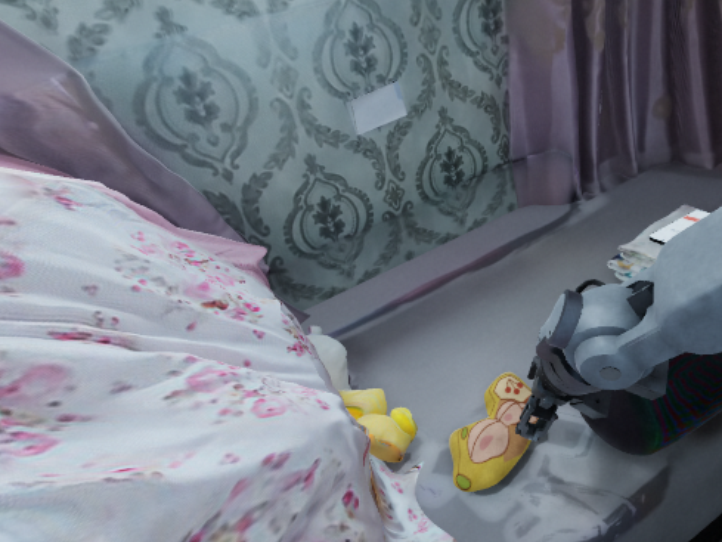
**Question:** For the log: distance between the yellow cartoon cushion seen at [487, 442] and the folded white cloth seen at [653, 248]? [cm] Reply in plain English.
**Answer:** The vector from the yellow cartoon cushion seen at [487, 442] to the folded white cloth seen at [653, 248] has a length of 57.6 cm.

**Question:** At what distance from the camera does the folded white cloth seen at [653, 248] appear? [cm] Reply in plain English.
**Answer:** The range from the camera to the folded white cloth seen at [653, 248] is 104.1 cm.

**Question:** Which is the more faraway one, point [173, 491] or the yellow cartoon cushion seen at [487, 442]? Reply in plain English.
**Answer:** As for point [173, 491] and the yellow cartoon cushion seen at [487, 442], the farther away is the yellow cartoon cushion seen at [487, 442].

